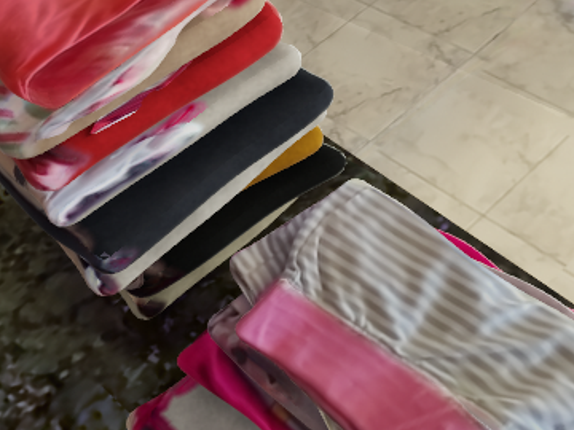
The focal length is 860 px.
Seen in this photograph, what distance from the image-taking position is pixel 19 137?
43.8 cm

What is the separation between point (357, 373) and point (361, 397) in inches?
0.55

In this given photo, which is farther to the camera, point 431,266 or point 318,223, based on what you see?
point 318,223

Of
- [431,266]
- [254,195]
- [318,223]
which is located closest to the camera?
[431,266]

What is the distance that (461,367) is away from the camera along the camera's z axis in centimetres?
43.2

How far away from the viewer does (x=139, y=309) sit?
0.588 meters

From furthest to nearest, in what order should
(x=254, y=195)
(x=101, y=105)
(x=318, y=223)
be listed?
(x=254, y=195) → (x=318, y=223) → (x=101, y=105)

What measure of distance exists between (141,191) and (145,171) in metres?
0.013

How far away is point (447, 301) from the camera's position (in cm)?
46.0

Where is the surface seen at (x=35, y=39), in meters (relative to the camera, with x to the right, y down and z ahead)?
(-0.129, -0.091, 0.444)

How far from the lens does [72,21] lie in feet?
1.464

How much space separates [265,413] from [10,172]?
0.208 m

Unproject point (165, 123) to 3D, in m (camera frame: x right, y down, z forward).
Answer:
(-0.071, -0.054, 0.503)

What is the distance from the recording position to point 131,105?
18.72 inches

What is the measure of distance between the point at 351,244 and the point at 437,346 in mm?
86

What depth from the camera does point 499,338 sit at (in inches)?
17.27

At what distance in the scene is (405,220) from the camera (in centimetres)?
50.3

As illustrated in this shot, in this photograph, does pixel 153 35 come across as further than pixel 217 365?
No

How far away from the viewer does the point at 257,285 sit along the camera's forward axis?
49.7 centimetres

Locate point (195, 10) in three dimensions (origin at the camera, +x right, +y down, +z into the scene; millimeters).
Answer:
(-49, -109, 459)

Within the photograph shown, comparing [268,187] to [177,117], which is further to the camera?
[268,187]

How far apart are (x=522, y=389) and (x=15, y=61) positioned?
0.989 ft

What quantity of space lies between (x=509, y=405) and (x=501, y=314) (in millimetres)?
53
